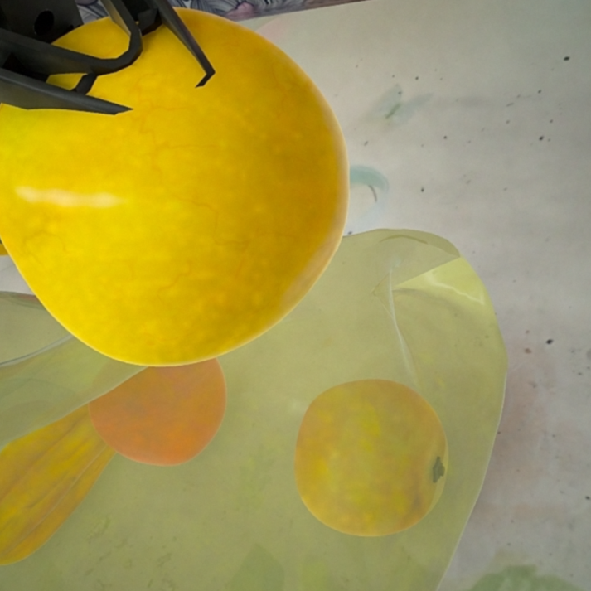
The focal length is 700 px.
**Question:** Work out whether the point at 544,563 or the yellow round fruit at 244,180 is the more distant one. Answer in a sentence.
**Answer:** Between the point at 544,563 and the yellow round fruit at 244,180, the one lying at greater depth is the point at 544,563.

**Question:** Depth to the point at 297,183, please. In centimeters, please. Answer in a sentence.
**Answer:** The distance between the lens and the point at 297,183 is 11.8 centimeters.

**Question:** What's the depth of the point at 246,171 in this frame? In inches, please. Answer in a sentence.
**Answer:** From where the picture was taken, the point at 246,171 is about 4.4 inches away.

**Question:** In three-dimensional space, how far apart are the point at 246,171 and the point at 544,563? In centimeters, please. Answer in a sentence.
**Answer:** Taking depth into account, the point at 246,171 and the point at 544,563 are 22.2 centimeters apart.

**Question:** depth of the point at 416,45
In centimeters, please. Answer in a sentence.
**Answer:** In camera coordinates, the point at 416,45 has a depth of 51.3 centimeters.

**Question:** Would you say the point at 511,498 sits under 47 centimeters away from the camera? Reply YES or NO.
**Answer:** YES

